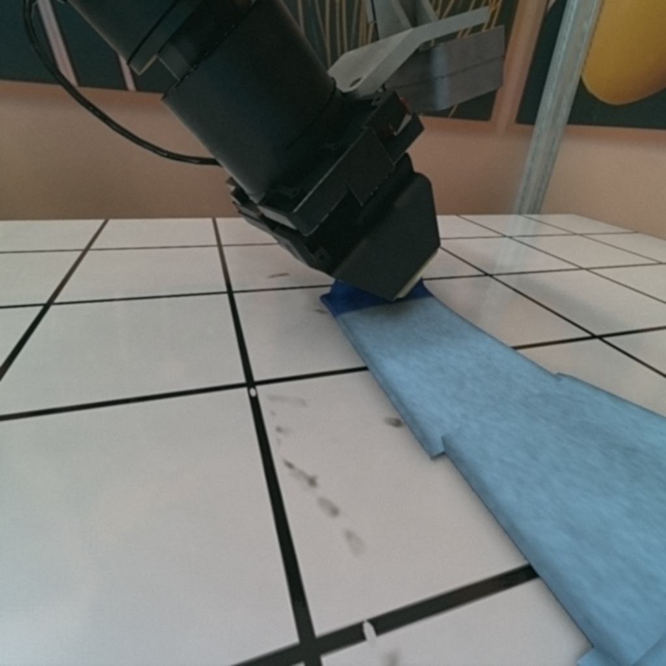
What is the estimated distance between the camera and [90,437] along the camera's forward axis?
136 millimetres

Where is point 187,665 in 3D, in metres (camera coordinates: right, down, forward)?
(-0.031, 0.071, 0.083)

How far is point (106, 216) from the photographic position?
0.458 metres

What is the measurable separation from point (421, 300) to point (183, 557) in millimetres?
169

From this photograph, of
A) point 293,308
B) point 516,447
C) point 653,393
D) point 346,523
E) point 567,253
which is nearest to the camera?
point 346,523

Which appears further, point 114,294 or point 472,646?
point 114,294

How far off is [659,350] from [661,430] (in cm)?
9.1

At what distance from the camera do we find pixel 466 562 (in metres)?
0.106

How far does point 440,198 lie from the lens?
588 millimetres

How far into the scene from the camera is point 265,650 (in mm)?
86

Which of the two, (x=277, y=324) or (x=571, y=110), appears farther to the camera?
(x=571, y=110)

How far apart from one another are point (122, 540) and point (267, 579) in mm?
41

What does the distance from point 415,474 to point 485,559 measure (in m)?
0.032

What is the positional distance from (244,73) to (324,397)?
0.121 metres

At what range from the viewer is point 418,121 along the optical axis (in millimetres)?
150

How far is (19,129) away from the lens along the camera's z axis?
39.5cm

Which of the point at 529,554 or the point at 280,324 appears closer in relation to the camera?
the point at 529,554

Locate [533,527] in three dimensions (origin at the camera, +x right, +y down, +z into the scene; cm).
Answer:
(5.7, 5.5, 11.1)

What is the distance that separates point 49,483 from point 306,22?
0.502 metres

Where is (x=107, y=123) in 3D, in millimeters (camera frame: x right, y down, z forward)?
(-85, -79, 146)

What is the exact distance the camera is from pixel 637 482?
12.7 centimetres

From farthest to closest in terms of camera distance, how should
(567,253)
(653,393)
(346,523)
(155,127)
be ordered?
(155,127)
(567,253)
(653,393)
(346,523)

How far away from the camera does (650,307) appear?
271 mm
